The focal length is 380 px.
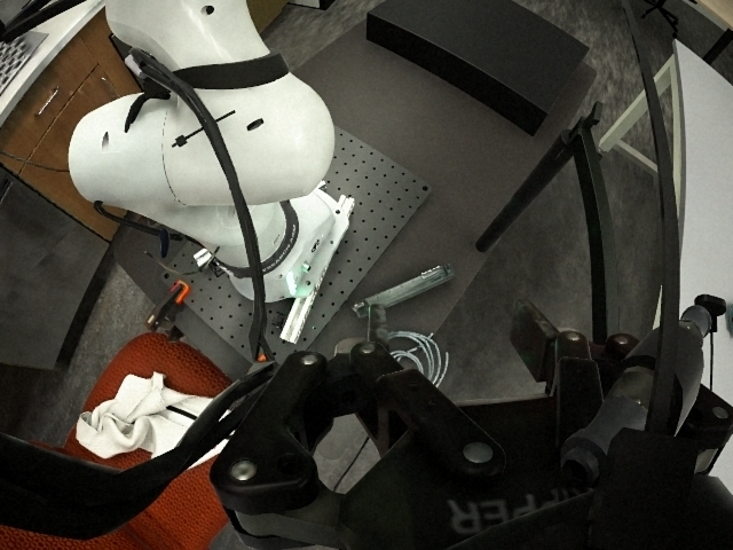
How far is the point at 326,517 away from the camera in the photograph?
0.068 m

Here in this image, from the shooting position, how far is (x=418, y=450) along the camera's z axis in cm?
8.0

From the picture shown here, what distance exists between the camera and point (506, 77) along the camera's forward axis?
70.3 cm

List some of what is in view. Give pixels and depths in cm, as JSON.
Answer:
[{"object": "wooden drawer", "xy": [55, 87], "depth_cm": 79.3}, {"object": "grey-green bar", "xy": [438, 279], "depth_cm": 62.5}, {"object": "coiled cord", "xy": [403, 334], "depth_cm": 61.7}]

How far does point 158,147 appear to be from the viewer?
0.248 metres

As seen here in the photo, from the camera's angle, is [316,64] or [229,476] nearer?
[229,476]

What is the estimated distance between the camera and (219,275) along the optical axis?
25.22 inches

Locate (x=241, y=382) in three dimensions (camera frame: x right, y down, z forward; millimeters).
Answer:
(-36, 30, 101)

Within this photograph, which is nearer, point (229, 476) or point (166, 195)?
point (229, 476)

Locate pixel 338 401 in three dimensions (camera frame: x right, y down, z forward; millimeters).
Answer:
(-9, 40, 116)

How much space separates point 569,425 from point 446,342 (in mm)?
1351

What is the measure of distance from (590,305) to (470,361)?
61.0 cm

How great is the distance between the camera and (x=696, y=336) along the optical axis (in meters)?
0.067

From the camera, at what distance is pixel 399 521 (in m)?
0.061

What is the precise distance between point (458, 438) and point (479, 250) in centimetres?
63.7

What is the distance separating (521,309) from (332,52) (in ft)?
2.897

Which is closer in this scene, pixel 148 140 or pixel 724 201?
pixel 148 140

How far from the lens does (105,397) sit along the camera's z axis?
79.8cm
